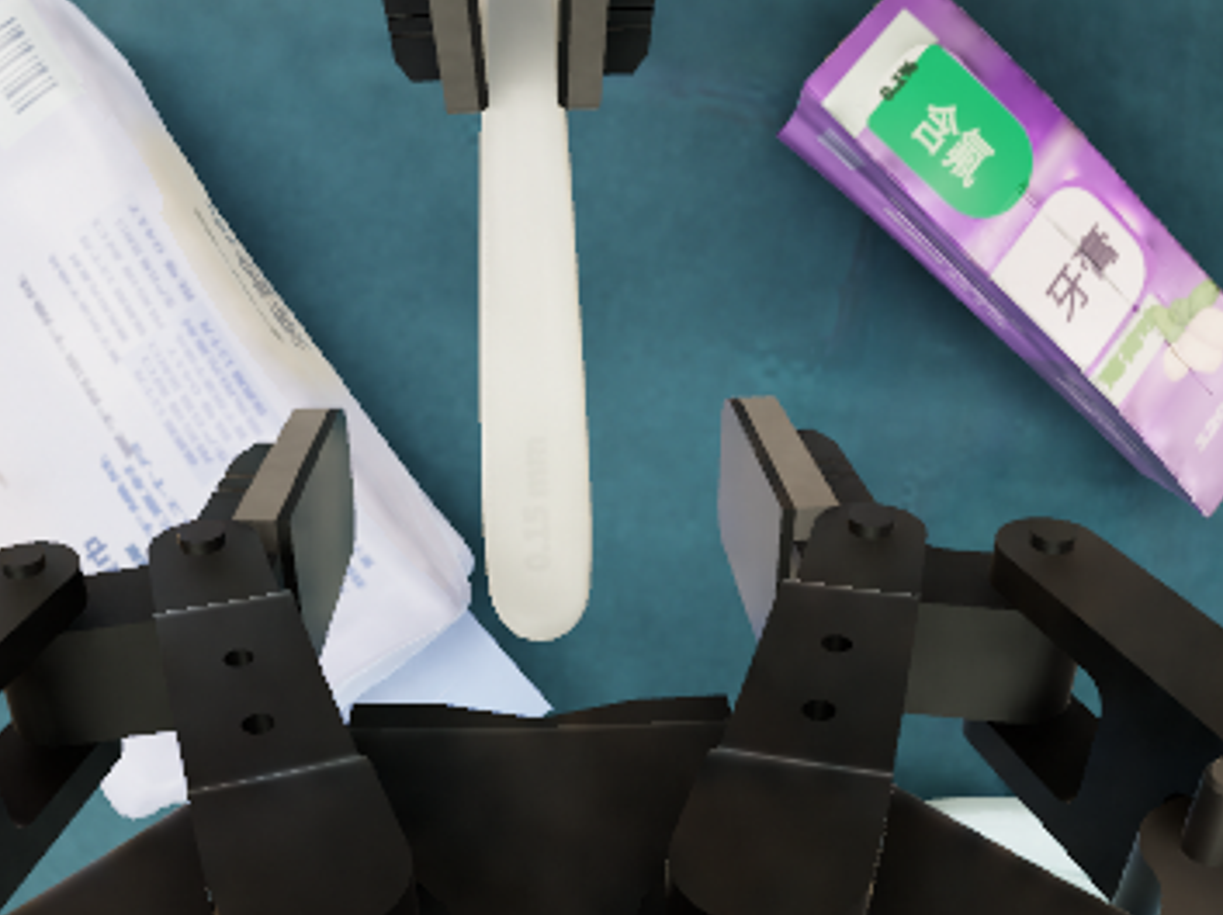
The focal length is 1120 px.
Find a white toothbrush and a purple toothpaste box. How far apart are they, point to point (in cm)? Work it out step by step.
White toothbrush: pixel (521, 136), depth: about 16.6 cm
Purple toothpaste box: pixel (1020, 202), depth: about 30.1 cm
Gap across the image: about 13.8 cm
Depth gap = 30.1 - 16.6 = 13.5 cm
Distance = sqrt(gap across the image^2 + depth gap^2) = sqrt(13.8^2 + 13.5^2) = 19.3 cm
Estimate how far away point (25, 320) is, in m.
0.262
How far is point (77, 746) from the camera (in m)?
0.105
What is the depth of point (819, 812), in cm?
6.1
